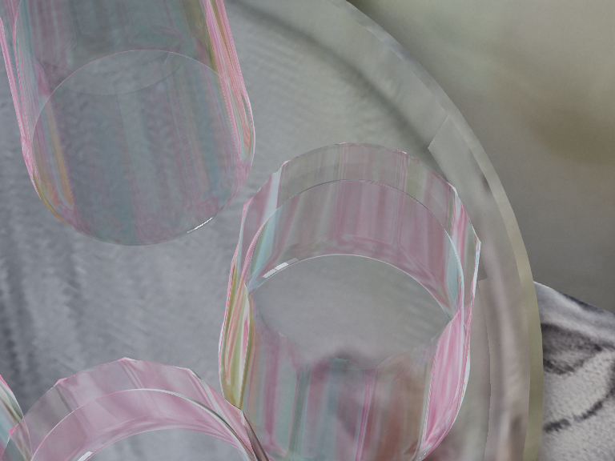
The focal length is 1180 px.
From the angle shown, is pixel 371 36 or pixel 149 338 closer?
pixel 149 338

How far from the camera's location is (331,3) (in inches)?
15.93

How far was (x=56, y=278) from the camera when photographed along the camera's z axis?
38.2 cm

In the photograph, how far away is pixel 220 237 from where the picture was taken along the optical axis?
0.389 m

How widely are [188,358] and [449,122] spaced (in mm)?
114

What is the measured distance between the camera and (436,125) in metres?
0.394

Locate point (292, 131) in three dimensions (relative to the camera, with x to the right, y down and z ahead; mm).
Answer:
(-5, -34, 406)

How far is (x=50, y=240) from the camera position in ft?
1.271

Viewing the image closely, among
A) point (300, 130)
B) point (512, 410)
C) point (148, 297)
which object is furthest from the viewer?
point (300, 130)

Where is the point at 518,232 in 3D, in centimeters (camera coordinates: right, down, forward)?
(6.6, 0.1, 37.1)

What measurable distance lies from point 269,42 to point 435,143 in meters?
0.072

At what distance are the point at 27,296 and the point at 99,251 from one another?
2.7 cm

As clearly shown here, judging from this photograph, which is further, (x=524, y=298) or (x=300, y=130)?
(x=300, y=130)

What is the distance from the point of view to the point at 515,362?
1.186 feet

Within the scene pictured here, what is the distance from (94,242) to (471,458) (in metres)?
0.139

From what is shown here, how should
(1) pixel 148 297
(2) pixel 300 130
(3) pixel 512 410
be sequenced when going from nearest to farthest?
(3) pixel 512 410 → (1) pixel 148 297 → (2) pixel 300 130

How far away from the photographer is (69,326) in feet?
1.231

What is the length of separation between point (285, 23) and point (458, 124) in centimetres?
7.8

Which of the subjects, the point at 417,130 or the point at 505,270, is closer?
the point at 505,270

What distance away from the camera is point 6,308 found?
0.377 m

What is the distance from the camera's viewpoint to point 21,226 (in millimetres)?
389

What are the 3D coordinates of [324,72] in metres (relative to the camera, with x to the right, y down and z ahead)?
(0.006, -0.056, 0.416)
